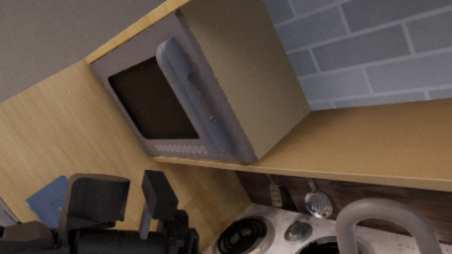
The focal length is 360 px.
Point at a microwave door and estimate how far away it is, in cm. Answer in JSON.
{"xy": [143, 90], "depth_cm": 55.8}
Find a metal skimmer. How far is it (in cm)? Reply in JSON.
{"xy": [314, 199], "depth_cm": 63.8}
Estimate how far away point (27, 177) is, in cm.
58.2
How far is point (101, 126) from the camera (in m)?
0.649
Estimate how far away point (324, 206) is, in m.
0.628
